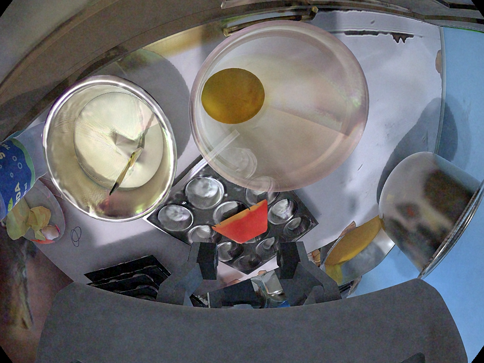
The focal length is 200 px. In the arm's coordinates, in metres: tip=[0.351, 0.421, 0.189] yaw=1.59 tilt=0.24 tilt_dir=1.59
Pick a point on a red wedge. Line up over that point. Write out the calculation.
Red wedge: at (239, 228)
Going straight down, the gripper lands at: (208, 131)
Error right in the picture ≈ 0.049 m
Error up in the picture ≈ -0.213 m
Picture right, in the arm's axes = (cos(yaw), sin(yaw)) = (cos(1.59), sin(1.59)) = (-0.019, 1.000)
Picture up, in the arm's axes = (-sin(yaw), cos(yaw)) = (-1.000, -0.019)
Move = error right × picture right + error up × picture up = 0.049 × (-0.019, 1.000) + (-0.213) × (-1.000, -0.019) = (0.212, 0.053) m
Target = tip + move = (0.351, 0.421) + (0.212, 0.053) = (0.563, 0.474) m
Distance to move = √(0.212² + 0.053²) = 0.219 m
Lined up already (within 0.02 m)? 0.219 ≥ 0.02, so no
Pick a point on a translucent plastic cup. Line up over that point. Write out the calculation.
Translucent plastic cup: at (266, 132)
Going straight down, the gripper lands at: (208, 131)
Error right in the picture ≈ 0.067 m
Error up in the picture ≈ 0.023 m
Picture right, in the arm's axes = (cos(yaw), sin(yaw)) = (cos(1.59), sin(1.59)) = (-0.019, 1.000)
Picture up, in the arm's axes = (-sin(yaw), cos(yaw)) = (-1.000, -0.019)
Move = error right × picture right + error up × picture up = 0.067 × (-0.019, 1.000) + 0.023 × (-1.000, -0.019) = (-0.024, 0.067) m
Target = tip + move = (0.351, 0.421) + (-0.024, 0.067) = (0.327, 0.488) m
Distance to move = √((-0.024)² + 0.067²) = 0.071 m
Lined up already (within 0.02 m)? 0.071 ≥ 0.02, so no
